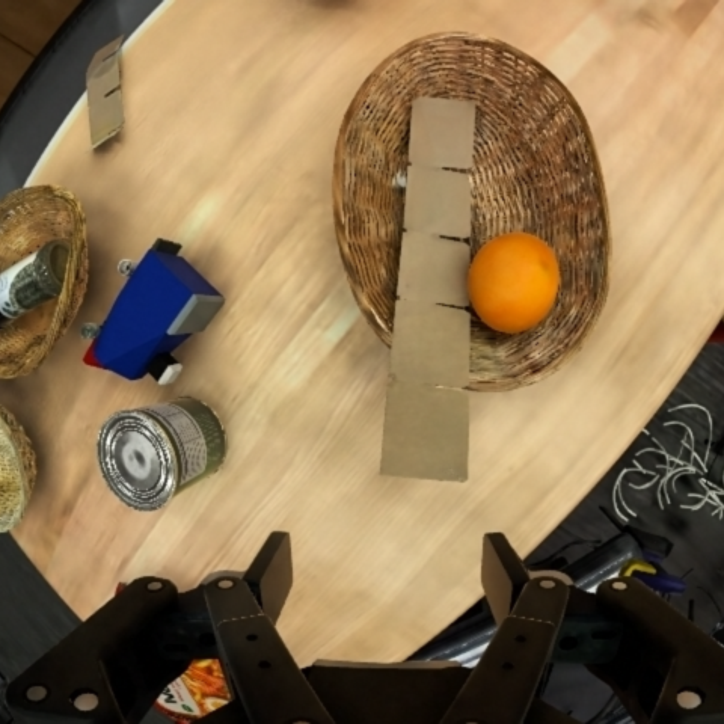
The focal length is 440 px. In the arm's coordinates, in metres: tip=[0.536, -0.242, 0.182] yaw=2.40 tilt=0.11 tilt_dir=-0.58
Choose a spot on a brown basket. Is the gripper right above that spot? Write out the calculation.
Brown basket: pixel (368, 175)
Where the gripper would land: (410, 448)
Offset right in the picture ≈ -0.025 m
Offset up in the picture ≈ 0.180 m
Picture right, in the arm's axes = (cos(yaw), sin(yaw)) = (cos(2.40), sin(2.40)) = (-0.737, 0.675)
Picture up, in the arm's axes = (-sin(yaw), cos(yaw)) = (-0.675, -0.737)
Move = offset right × picture right + offset up × picture up = -0.025 × (-0.737, 0.675) + 0.180 × (-0.675, -0.737) = (-0.103, -0.150) m
New position = tip + move = (0.536, -0.242) + (-0.103, -0.150) = (0.433, -0.392) m
Distance to move = √((-0.103)² + (-0.150)²) = 0.182 m
Lined up (within 0.02 m)? 0.182 ≥ 0.02, so no
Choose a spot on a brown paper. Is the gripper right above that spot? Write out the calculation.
Brown paper: pixel (444, 130)
Where the gripper would land: (410, 448)
Offset right in the picture ≈ 0.024 m
Offset up in the picture ≈ 0.218 m
Picture right, in the arm's axes = (cos(yaw), sin(yaw)) = (cos(2.40), sin(2.40)) = (-0.737, 0.675)
Picture up, in the arm's axes = (-sin(yaw), cos(yaw)) = (-0.675, -0.737)
Move = offset right × picture right + offset up × picture up = 0.024 × (-0.737, 0.675) + 0.218 × (-0.675, -0.737) = (-0.165, -0.144) m
New position = tip + move = (0.536, -0.242) + (-0.165, -0.144) = (0.371, -0.386) m
Distance to move = √((-0.165)² + (-0.144)²) = 0.219 m
Lined up (within 0.02 m)? 0.219 ≥ 0.02, so no
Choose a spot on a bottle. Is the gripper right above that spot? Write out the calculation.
Bottle: pixel (24, 279)
Where the gripper would land: (410, 448)
Offset right in the picture ≈ -0.313 m
Offset up in the picture ≈ 0.128 m
Picture right, in the arm's axes = (cos(yaw), sin(yaw)) = (cos(2.40), sin(2.40)) = (-0.737, 0.675)
Picture up, in the arm's axes = (-sin(yaw), cos(yaw)) = (-0.675, -0.737)
Move = offset right × picture right + offset up × picture up = -0.313 × (-0.737, 0.675) + 0.128 × (-0.675, -0.737) = (0.144, -0.306) m
New position = tip + move = (0.536, -0.242) + (0.144, -0.306) = (0.680, -0.548) m
Distance to move = √(0.144² + (-0.306)²) = 0.338 m
Lined up (within 0.02 m)? 0.338 ≥ 0.02, so no
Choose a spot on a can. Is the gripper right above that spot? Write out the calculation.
Can: pixel (160, 451)
Where the gripper would land: (410, 448)
Offset right in the picture ≈ -0.148 m
Offset up in the picture ≈ 0.008 m
Picture right, in the arm's axes = (cos(yaw), sin(yaw)) = (cos(2.40), sin(2.40)) = (-0.737, 0.675)
Picture up, in the arm's axes = (-sin(yaw), cos(yaw)) = (-0.675, -0.737)
Move = offset right × picture right + offset up × picture up = -0.148 × (-0.737, 0.675) + 0.008 × (-0.675, -0.737) = (0.104, -0.106) m
New position = tip + move = (0.536, -0.242) + (0.104, -0.106) = (0.640, -0.348) m
Distance to move = √(0.104² + (-0.106)²) = 0.148 m
Lined up (within 0.02 m)? 0.148 ≥ 0.02, so no
